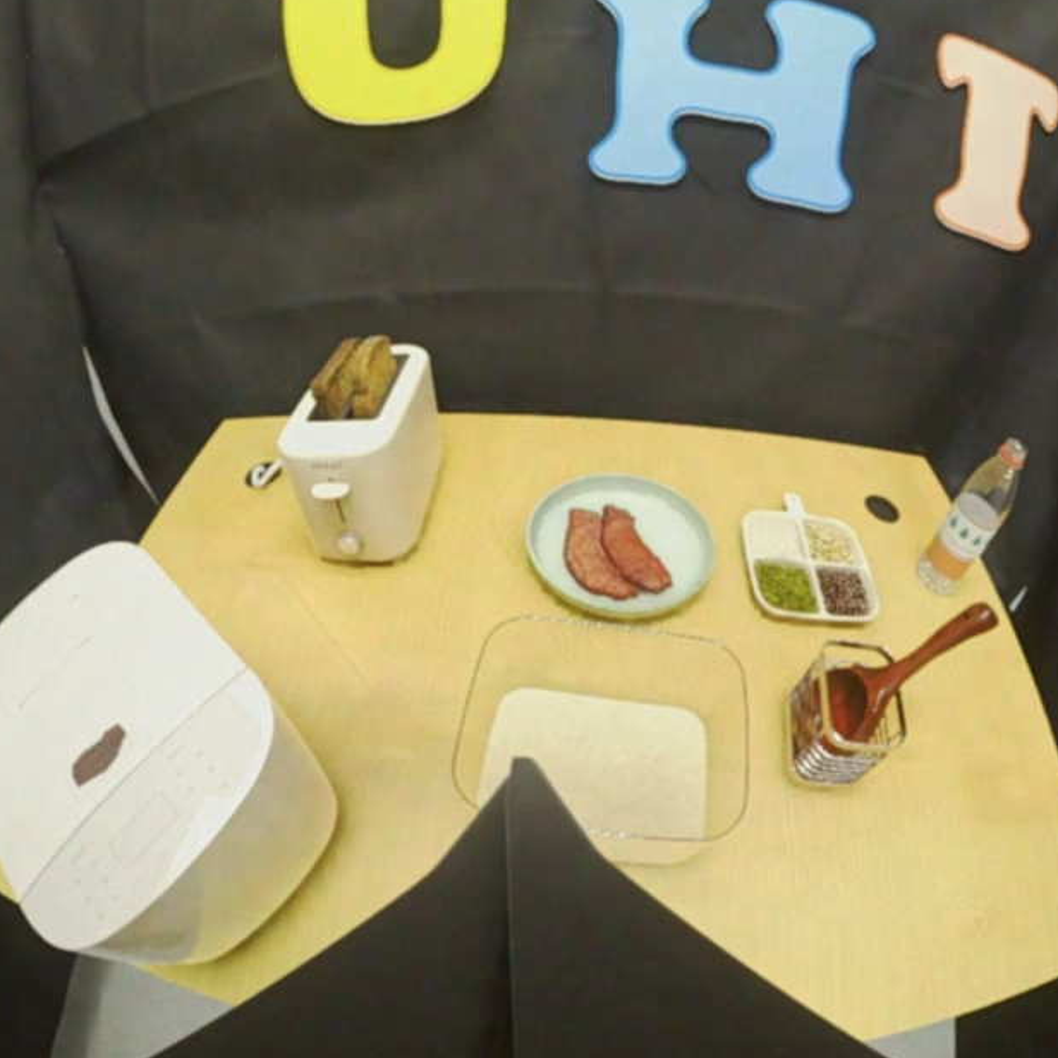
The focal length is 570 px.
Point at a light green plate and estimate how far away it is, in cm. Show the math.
Pixel: (691, 535)
Edges: (527, 546), (715, 546)
Span in pixels = 715 - 527 = 188 px
Actual span: about 21.0 cm
Depth = focal length * actual span / span in pixels = 570 * 21.0 / 188 = 63.7 cm
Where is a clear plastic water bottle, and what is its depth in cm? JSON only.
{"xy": [998, 473], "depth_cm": 46.1}
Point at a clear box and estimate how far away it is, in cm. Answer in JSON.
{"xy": [677, 675], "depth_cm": 46.4}
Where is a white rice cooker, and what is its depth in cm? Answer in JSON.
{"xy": [188, 772], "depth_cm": 27.2}
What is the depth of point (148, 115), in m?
0.49
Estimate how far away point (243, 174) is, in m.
0.59
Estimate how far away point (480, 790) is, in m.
0.44
